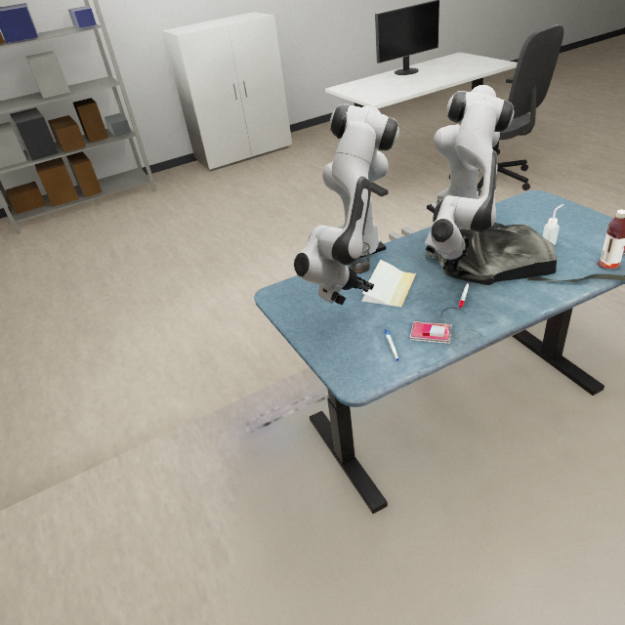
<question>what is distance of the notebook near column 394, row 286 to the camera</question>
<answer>approx. 1.95 m</answer>
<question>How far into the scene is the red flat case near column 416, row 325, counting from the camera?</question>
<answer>approx. 1.75 m</answer>
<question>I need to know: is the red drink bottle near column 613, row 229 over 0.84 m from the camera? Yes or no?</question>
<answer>yes</answer>
